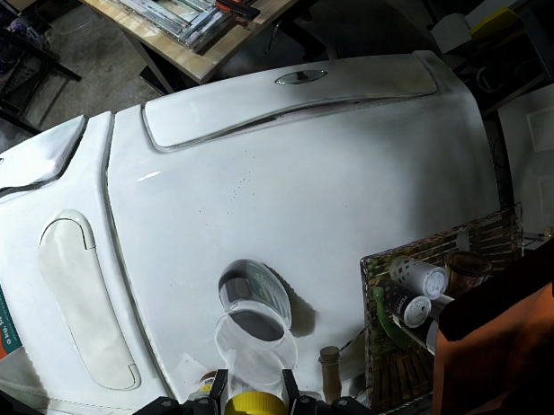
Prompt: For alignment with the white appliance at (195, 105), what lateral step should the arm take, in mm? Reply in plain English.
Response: The lateral move that lines the hand up with the white appliance at (195, 105) is 97mm to the left.

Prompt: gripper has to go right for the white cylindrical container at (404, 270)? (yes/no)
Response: Yes

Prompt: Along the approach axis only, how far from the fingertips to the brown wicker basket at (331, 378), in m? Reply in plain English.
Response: The fingertips would come level with the brown wicker basket at (331, 378) after a forward move of 0.068m.

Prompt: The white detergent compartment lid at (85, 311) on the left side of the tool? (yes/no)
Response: Yes

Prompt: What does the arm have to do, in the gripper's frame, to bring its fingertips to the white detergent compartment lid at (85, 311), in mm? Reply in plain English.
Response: Using the gripper's own axes, the move from the fingertips to the white detergent compartment lid at (85, 311) is 264mm to the left, 31mm down and 186mm forward.

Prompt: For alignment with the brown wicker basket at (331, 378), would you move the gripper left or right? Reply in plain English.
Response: For alignment with the brown wicker basket at (331, 378), the direction of travel is right.

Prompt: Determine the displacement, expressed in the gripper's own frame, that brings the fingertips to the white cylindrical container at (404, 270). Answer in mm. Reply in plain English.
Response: In the end effector's frame, the offset from the fingertips to the white cylindrical container at (404, 270) is 199mm to the right, 44mm up and 157mm forward.

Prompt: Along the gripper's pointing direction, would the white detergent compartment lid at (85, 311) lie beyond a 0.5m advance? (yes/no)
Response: No

